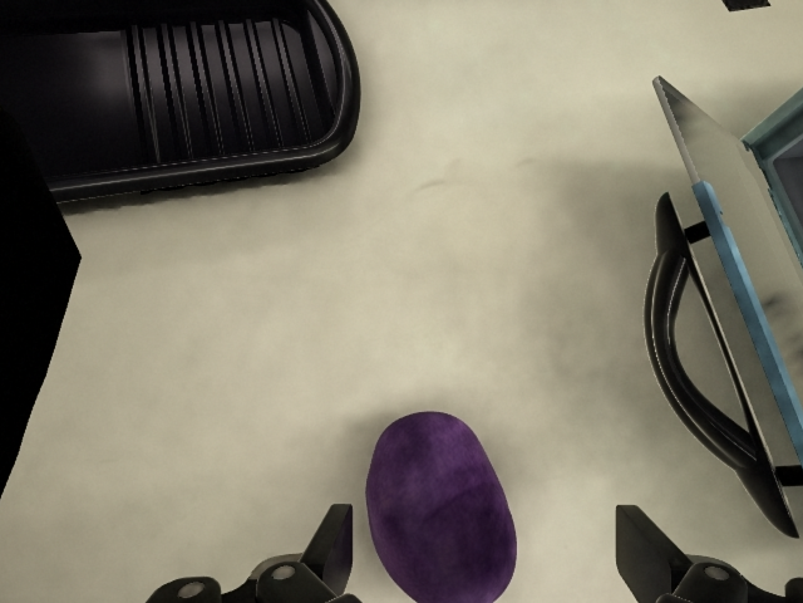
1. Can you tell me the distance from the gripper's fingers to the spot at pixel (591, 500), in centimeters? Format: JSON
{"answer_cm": 11.9}
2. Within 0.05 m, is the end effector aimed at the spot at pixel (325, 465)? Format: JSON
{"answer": false}
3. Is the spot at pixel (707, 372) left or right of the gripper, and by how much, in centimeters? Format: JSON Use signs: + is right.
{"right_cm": 15.4}
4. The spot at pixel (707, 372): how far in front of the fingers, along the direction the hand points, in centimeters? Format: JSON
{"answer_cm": 12.8}
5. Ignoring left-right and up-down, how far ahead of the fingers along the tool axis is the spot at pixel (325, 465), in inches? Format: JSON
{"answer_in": 2.9}
